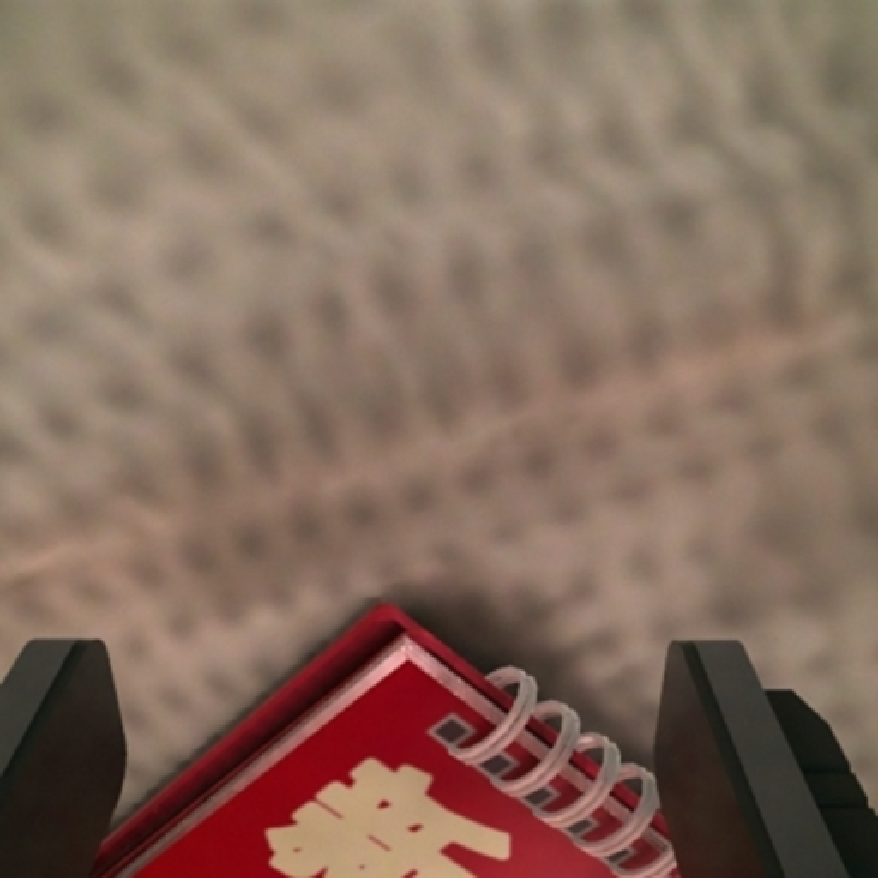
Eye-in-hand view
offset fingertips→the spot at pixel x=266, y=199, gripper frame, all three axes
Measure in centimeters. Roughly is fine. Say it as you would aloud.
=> Left by one centimetre / up by five centimetres / forward by two centimetres
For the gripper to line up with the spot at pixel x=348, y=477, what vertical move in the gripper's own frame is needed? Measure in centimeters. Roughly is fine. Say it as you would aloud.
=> Up by two centimetres
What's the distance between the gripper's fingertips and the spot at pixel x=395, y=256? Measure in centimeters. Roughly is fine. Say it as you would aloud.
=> Five centimetres
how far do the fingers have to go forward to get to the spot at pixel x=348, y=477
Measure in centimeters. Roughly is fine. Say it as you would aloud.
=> Two centimetres
